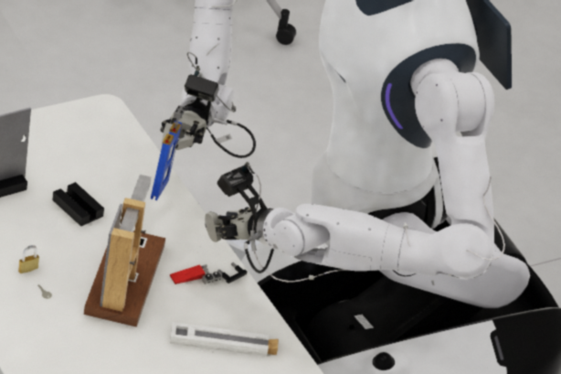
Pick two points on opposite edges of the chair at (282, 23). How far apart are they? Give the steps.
Actual span ≈ 12.5 cm
Opposite edges: (277, 2), (288, 44)
Apparent span = √((288 − 277)² + (44 − 2)²) = 43 px
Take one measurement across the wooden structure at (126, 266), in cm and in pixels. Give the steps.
Actual span ≈ 11.2 cm
Opposite edges: (102, 259), (154, 276)
Apparent span = √((154 − 102)² + (276 − 259)²) = 55 px
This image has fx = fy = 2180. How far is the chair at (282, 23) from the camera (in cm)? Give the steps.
Distance = focal length × actual span / apparent span = 2180 × 12.5 / 43 = 633.7 cm
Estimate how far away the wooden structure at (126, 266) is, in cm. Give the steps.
Distance = focal length × actual span / apparent span = 2180 × 11.2 / 55 = 443.9 cm
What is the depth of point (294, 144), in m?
5.805
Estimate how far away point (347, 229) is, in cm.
415.5
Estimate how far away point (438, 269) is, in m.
4.128
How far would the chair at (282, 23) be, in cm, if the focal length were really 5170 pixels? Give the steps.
Distance = focal length × actual span / apparent span = 5170 × 12.5 / 43 = 1502.9 cm
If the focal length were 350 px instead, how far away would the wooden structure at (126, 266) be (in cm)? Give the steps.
Distance = focal length × actual span / apparent span = 350 × 11.2 / 55 = 71.3 cm
